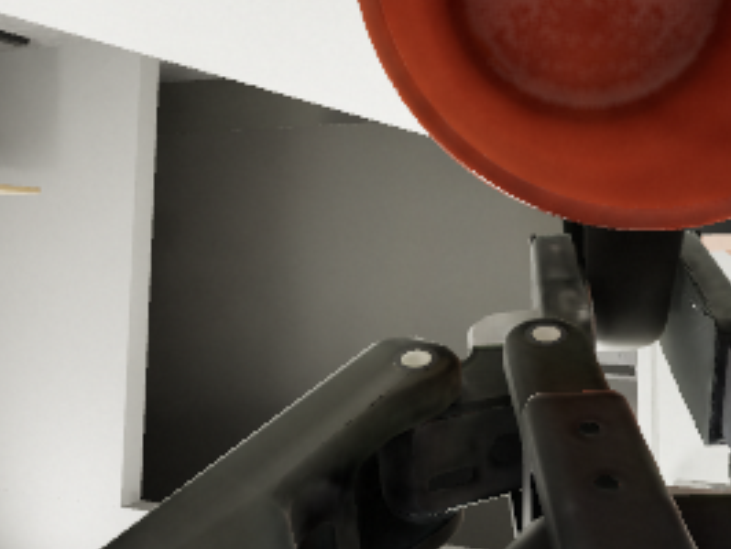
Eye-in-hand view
point (x=583, y=539) camera range	0.08 metres
point (x=419, y=440) distance from lens	0.12 metres
camera range to point (x=548, y=454)	0.09 metres
point (x=572, y=264) vs point (x=644, y=20) nearer	point (x=572, y=264)
point (x=361, y=369) depth from viewpoint	0.12 metres
point (x=707, y=163) distance from lens	0.14 metres
